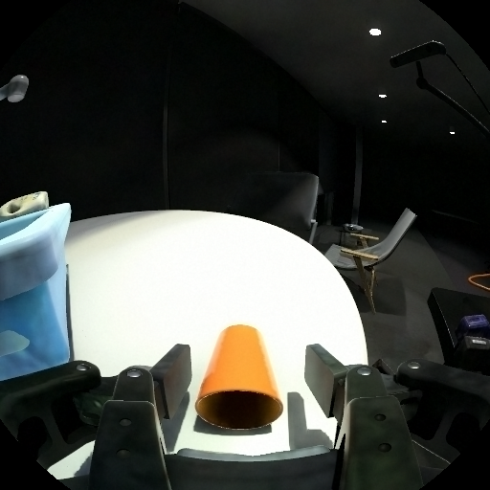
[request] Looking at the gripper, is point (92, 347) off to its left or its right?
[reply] left
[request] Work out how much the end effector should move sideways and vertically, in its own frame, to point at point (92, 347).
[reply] 121 mm left, 17 mm down
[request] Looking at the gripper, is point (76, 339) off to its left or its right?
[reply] left
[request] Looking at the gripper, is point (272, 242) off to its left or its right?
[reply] right
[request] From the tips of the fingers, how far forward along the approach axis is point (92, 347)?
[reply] approx. 22 mm
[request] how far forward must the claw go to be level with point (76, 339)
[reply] approx. 25 mm
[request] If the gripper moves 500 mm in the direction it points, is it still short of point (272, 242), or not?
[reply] no
